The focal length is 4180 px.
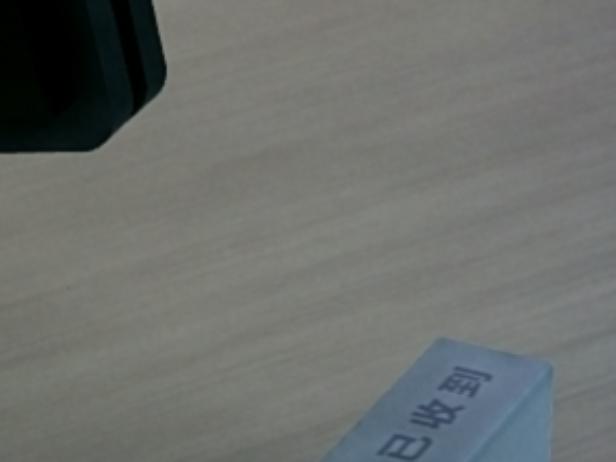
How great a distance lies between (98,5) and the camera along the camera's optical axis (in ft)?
1.479

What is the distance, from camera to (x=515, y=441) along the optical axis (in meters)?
0.453

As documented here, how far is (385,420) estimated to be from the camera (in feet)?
1.467

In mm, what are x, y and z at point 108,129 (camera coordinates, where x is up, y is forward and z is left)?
(11, 455, 22)

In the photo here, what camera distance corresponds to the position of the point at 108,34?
45.3 centimetres

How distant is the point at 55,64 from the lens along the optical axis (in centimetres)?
45.1

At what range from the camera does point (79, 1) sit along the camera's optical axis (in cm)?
44.9

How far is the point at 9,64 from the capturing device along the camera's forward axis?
17.62 inches

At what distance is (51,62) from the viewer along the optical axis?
0.450 m

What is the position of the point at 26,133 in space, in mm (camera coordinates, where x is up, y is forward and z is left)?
(11, 460, 31)

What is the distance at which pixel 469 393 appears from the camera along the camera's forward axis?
45.3 centimetres

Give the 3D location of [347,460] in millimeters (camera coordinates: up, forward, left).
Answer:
(-24, 439, -4)
